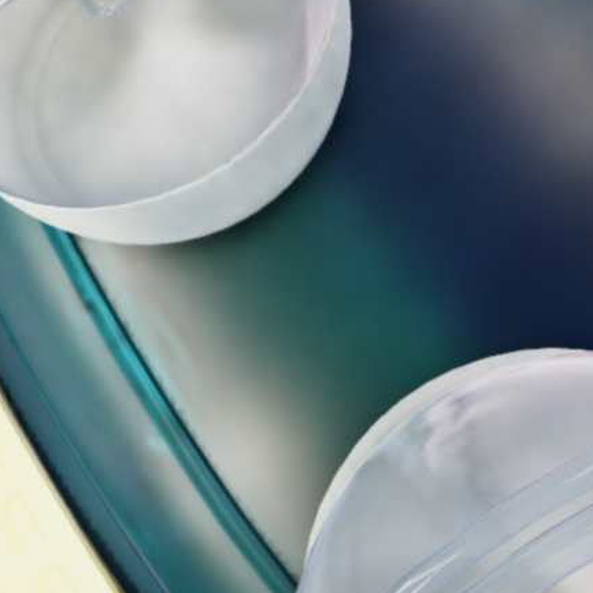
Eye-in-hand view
The distance separating point [351, 329] and the plastic cup located at [156, 69] is roughly 14.5cm.
Point [76, 378] sits deeper in the scene than the plastic cup located at [156, 69], by 12.2cm.
Point [222, 455] has a depth from the camera of 25.2cm.
From the camera's viewpoint, the closer of point [158, 456] and point [443, 381] is point [443, 381].
Point [76, 378] and point [443, 381] sit about 15.3cm from each other.
The distance from the camera to point [351, 329] is 25.1cm.
The distance from point [267, 575] to point [406, 141] is 18.7cm.
